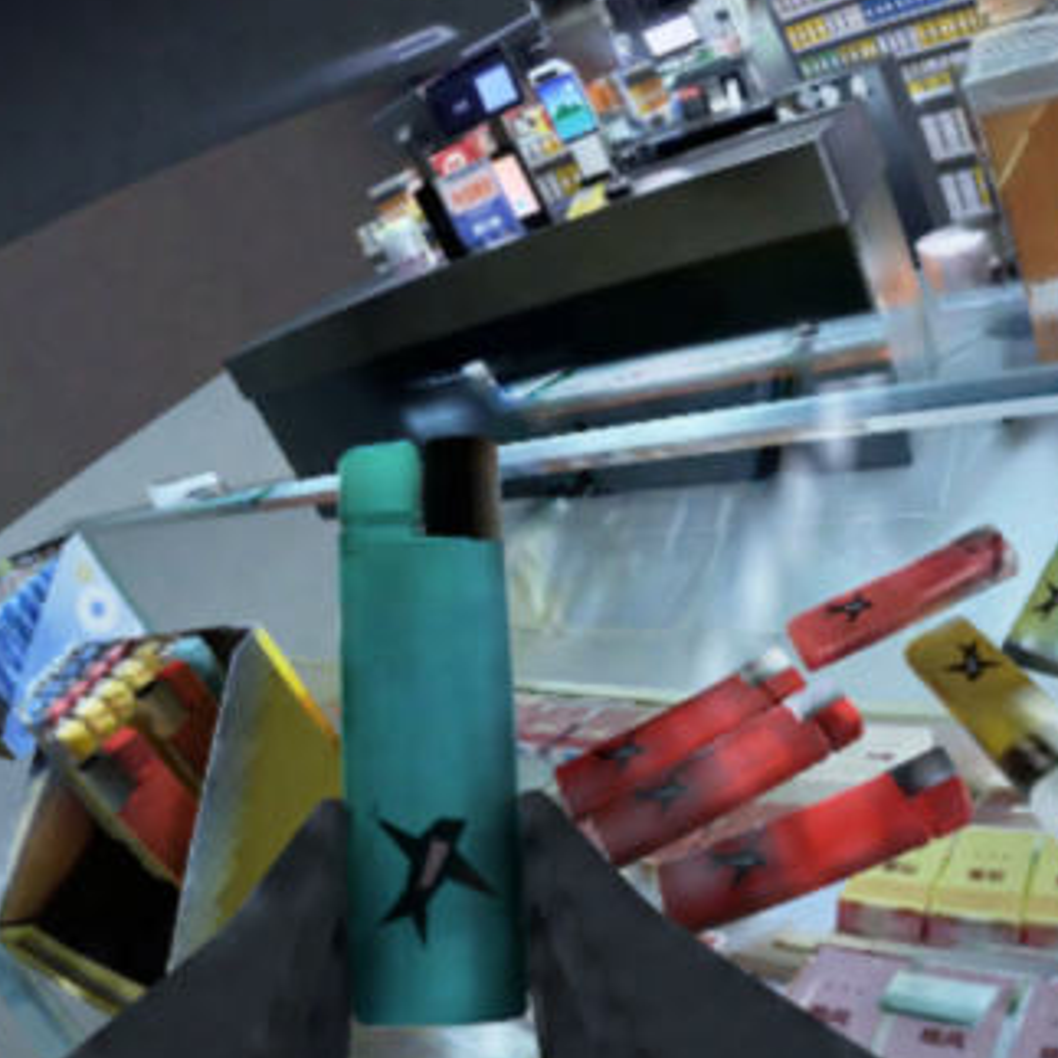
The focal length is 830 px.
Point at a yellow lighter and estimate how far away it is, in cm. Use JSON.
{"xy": [1026, 741], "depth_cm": 16.0}
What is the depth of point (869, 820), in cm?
17.0
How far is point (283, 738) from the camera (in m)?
0.26
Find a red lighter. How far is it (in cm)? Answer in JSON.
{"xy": [712, 702], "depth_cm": 23.5}
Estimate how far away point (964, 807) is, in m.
0.16
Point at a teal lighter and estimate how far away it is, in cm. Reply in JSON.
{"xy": [447, 692], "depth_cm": 10.5}
